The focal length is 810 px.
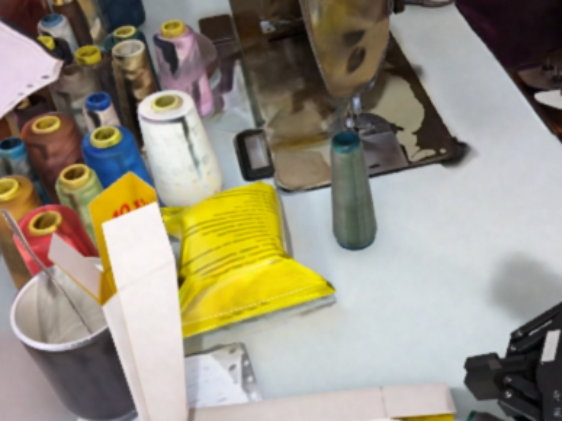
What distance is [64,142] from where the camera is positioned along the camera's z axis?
70.0 cm

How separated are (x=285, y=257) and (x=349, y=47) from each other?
0.21m

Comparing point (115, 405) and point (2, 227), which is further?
point (2, 227)

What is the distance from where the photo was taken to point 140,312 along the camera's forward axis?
0.49 meters

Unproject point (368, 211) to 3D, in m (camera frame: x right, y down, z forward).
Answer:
(0.072, 0.000, 0.668)

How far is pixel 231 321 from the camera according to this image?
0.63 m

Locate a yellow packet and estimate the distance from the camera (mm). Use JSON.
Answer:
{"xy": [228, 270], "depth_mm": 629}

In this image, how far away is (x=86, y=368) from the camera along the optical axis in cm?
54.8

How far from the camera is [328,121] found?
0.83 m

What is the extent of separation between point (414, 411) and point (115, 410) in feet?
0.68

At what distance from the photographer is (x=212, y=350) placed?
0.63 metres

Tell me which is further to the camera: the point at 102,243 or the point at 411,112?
the point at 411,112

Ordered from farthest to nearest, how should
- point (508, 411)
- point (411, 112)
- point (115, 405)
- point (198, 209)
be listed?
point (411, 112) → point (198, 209) → point (115, 405) → point (508, 411)

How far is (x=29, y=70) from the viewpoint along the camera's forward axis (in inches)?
28.36

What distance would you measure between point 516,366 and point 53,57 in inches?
19.50

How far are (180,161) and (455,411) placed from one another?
321mm

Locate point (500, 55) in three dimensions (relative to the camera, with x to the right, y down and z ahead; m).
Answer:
(0.400, -0.282, 1.437)

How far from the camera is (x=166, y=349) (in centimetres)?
50.9
